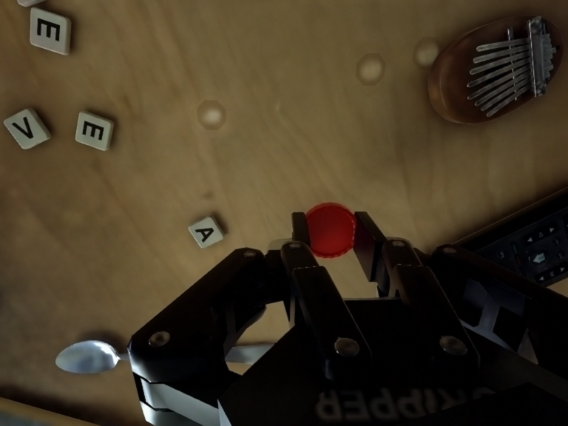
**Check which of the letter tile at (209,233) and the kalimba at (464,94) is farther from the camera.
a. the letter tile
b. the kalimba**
a. the letter tile

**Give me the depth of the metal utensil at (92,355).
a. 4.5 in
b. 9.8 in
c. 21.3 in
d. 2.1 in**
b. 9.8 in

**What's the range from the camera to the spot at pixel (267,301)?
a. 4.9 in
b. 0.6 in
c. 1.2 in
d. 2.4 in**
a. 4.9 in

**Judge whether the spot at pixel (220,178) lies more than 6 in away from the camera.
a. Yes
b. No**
a. Yes

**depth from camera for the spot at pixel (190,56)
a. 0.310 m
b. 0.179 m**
b. 0.179 m

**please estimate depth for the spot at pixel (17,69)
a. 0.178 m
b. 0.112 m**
a. 0.178 m

